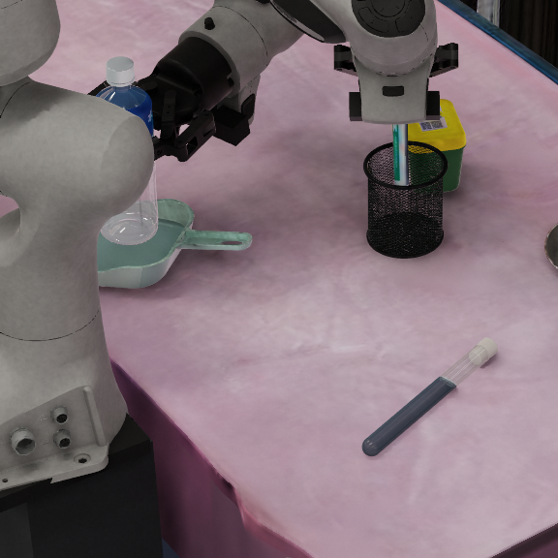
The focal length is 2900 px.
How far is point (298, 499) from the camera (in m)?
2.788
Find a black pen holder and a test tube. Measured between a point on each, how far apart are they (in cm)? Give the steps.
Black pen holder: at (418, 238), depth: about 309.1 cm
Test tube: at (396, 425), depth: about 284.6 cm
Gap across the image: about 18.9 cm
Depth gap = 309.1 - 284.6 = 24.5 cm
Distance = sqrt(gap across the image^2 + depth gap^2) = sqrt(18.9^2 + 24.5^2) = 30.9 cm
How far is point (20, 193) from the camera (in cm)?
264.8
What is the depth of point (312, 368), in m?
2.953
